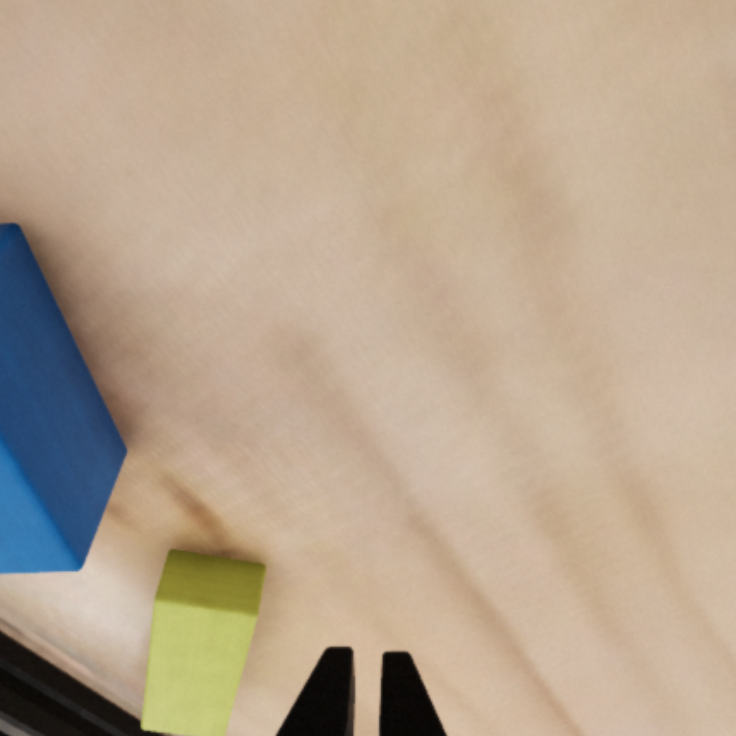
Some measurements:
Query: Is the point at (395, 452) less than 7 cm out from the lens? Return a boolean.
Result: False
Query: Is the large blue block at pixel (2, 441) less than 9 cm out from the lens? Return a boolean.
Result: False
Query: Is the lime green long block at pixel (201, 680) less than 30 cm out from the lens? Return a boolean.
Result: True
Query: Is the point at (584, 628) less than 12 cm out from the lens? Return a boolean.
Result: False
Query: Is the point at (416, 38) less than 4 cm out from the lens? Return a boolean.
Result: False
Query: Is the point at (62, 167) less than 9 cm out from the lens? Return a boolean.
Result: False
